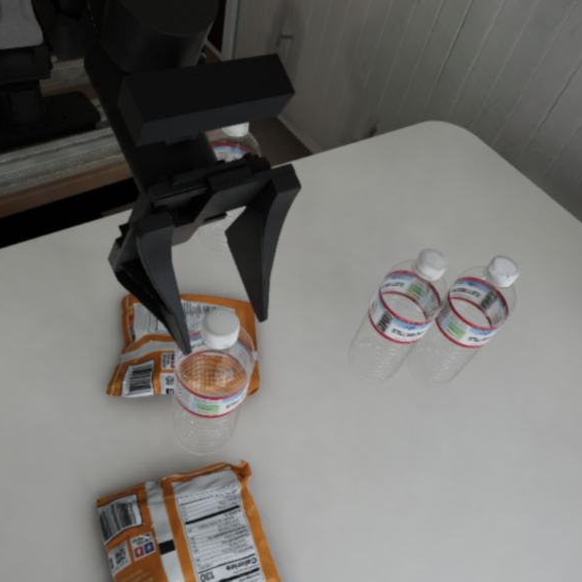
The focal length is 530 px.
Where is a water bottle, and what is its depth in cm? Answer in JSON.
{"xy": [201, 383], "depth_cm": 40.6}
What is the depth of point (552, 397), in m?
0.669
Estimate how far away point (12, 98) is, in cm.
69.4
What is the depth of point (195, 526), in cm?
45.0
